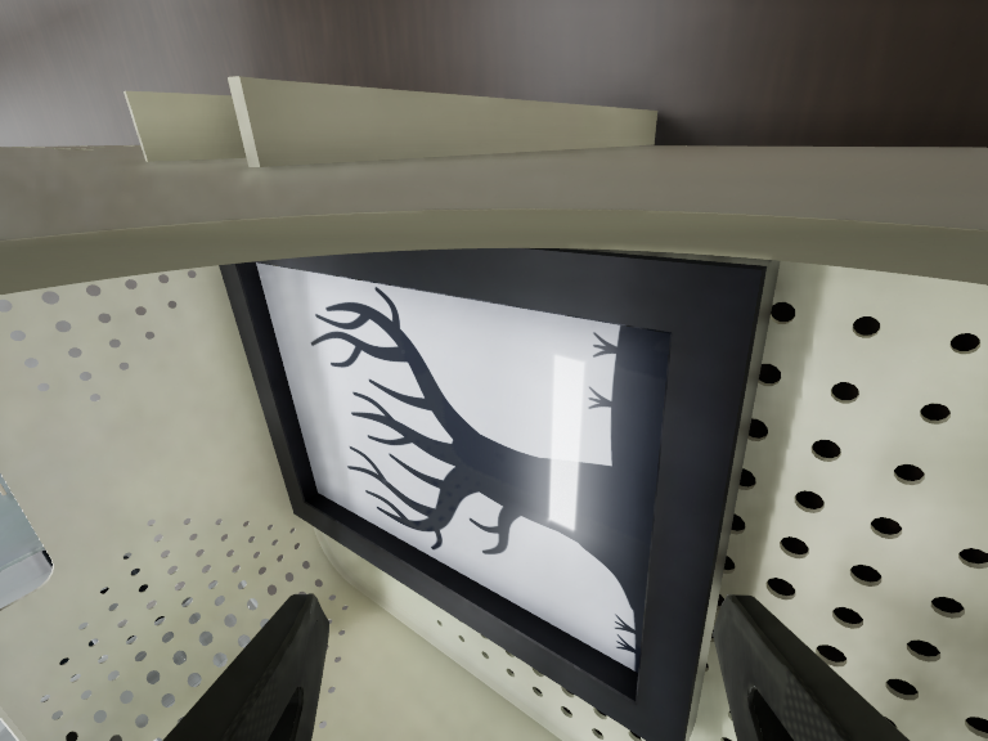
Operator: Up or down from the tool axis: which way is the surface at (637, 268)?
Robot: up
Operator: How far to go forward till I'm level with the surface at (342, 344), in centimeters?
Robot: 10.9 centimeters
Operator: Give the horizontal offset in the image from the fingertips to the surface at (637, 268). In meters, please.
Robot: right: 0.023 meters
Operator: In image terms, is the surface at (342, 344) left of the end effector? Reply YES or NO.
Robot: YES
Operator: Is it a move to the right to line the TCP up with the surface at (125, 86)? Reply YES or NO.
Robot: NO
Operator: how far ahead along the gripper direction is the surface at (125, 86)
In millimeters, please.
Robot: 219 millimeters
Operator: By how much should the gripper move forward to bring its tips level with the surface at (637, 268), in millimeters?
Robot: 36 millimeters
